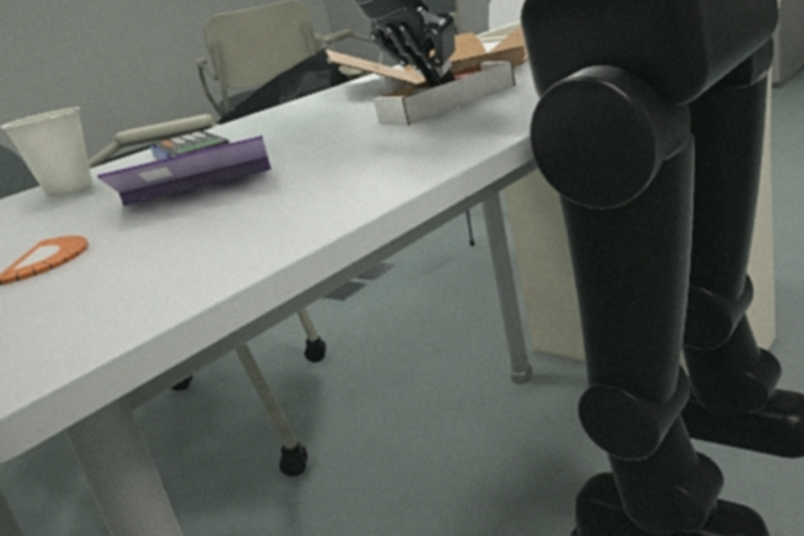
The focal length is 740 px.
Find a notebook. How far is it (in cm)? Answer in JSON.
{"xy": [227, 168], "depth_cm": 77.0}
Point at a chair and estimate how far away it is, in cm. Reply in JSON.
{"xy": [299, 456], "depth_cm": 151.2}
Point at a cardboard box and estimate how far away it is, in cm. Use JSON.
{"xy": [472, 85], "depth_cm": 92.5}
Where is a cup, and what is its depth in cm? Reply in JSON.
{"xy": [53, 133], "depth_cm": 82.9}
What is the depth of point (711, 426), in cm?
102.6
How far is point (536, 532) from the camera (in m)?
1.261
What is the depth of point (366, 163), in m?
0.734
